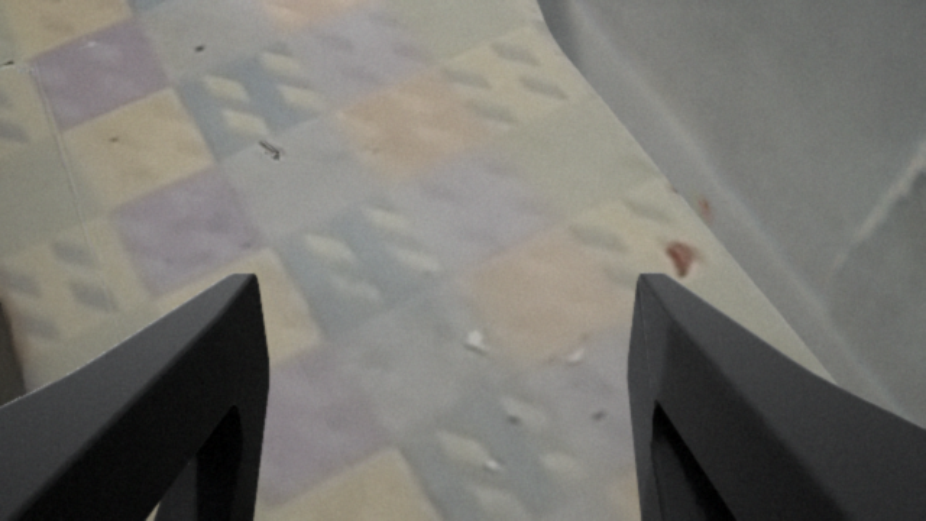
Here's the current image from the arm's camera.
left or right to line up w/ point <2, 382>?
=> Left.
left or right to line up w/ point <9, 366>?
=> Left.
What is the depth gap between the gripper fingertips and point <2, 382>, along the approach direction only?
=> Approx. 6.0 cm.
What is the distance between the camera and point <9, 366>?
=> Approx. 20.7 cm.
